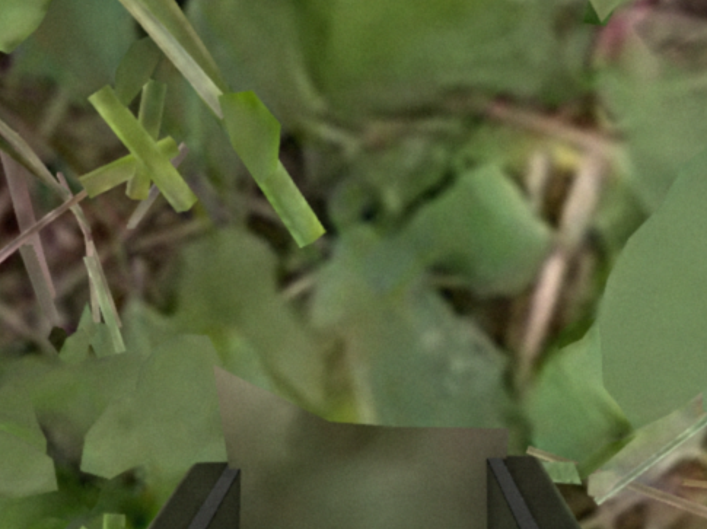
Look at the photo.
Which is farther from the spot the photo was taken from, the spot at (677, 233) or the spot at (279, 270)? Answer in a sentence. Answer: Ranking the spot at (677, 233) and the spot at (279, 270) by depth, the farther comes out as the spot at (279, 270).
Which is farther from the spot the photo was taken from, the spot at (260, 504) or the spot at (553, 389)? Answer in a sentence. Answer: Ranking the spot at (260, 504) and the spot at (553, 389) by depth, the farther comes out as the spot at (553, 389).
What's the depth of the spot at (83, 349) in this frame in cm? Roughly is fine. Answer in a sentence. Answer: The camera sees the spot at (83, 349) at a depth of 24 centimeters.
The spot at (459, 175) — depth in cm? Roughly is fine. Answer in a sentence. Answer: The spot at (459, 175) has a depth from the camera of 24 centimeters.
